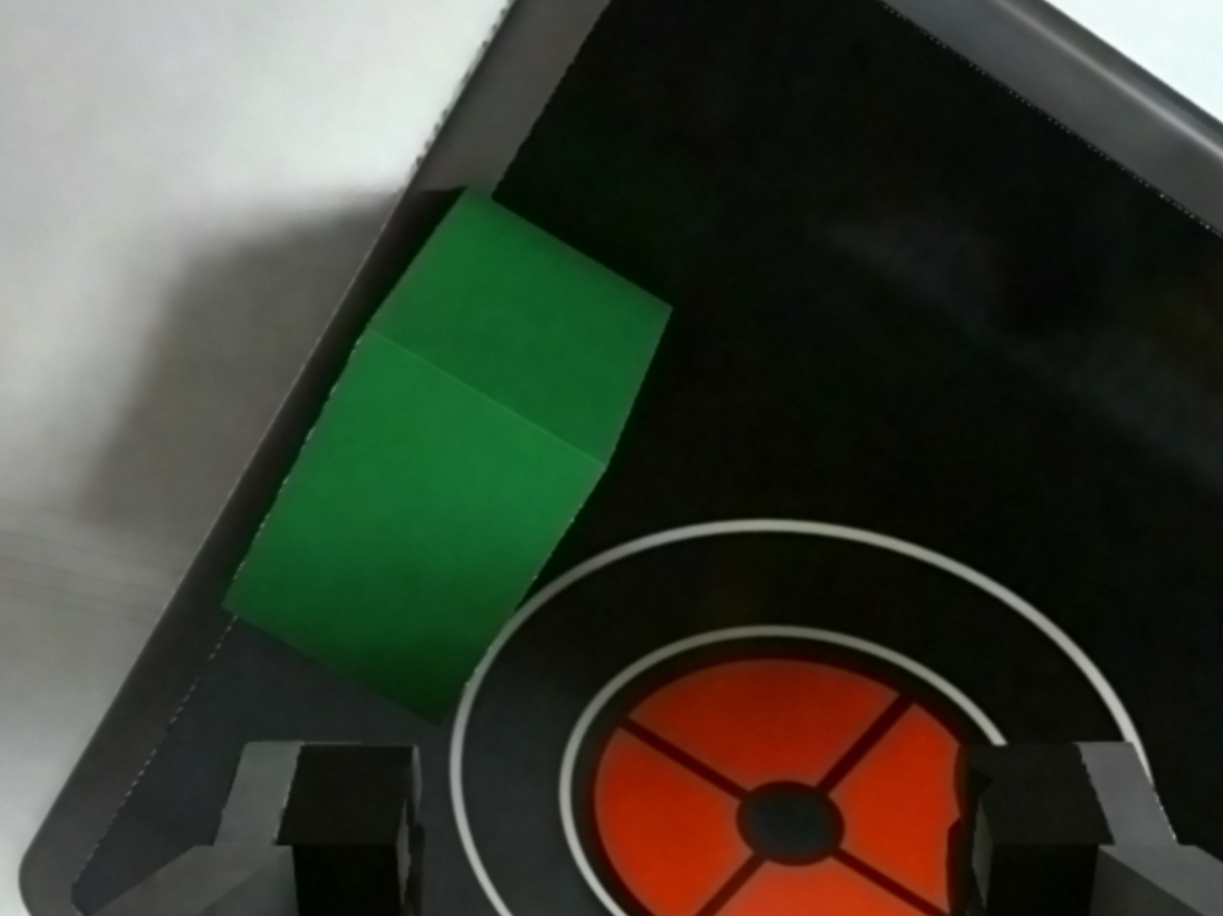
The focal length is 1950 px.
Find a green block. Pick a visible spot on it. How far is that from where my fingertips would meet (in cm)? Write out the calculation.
Where the fingertips would meet: pixel (686, 799), depth ≈ 17.2 cm
Green block: pixel (450, 394), depth ≈ 18.4 cm
Forward = object depth - fingertip depth = 18.4 - 17.2 = 1.2 cm
Right of the fingertips ≈ -2.2 cm
Down from the fingertips ≈ -3.7 cm
Straight-line distance = sqrt(forward^2 + right^2 + down^2) = sqrt(1.2^2 + (-2.2)^2 + (-3.7)^2) = 4.5 cm
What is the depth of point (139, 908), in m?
0.143
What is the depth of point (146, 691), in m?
0.260
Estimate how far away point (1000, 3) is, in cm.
19.1
